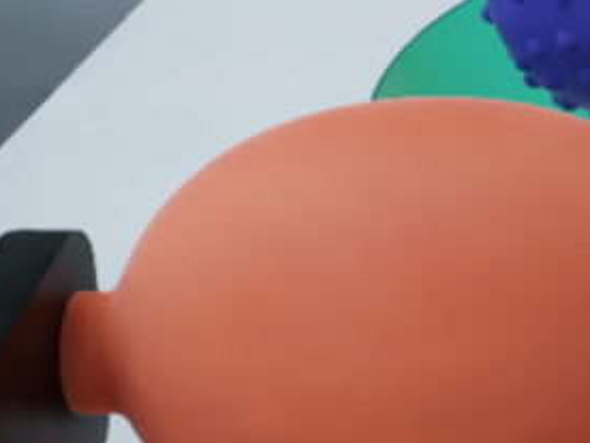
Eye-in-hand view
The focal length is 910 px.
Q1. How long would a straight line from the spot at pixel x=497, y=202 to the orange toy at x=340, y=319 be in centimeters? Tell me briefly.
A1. About 1.3 cm.

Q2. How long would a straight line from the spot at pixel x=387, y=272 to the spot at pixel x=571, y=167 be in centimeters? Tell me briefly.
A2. About 1.6 cm.

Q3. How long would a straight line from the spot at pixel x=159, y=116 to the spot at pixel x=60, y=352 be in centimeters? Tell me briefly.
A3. About 37.0 cm.

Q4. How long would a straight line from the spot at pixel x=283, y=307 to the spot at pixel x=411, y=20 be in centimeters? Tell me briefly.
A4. About 40.2 cm.

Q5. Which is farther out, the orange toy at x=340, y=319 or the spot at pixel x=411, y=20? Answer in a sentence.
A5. The spot at pixel x=411, y=20 sits farther back.

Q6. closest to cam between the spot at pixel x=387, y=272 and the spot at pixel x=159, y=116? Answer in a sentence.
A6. I'd say the spot at pixel x=387, y=272.

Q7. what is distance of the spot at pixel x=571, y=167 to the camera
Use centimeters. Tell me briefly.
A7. Roughly 6.4 cm from the viewpoint.

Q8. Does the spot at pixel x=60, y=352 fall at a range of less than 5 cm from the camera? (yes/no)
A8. No.

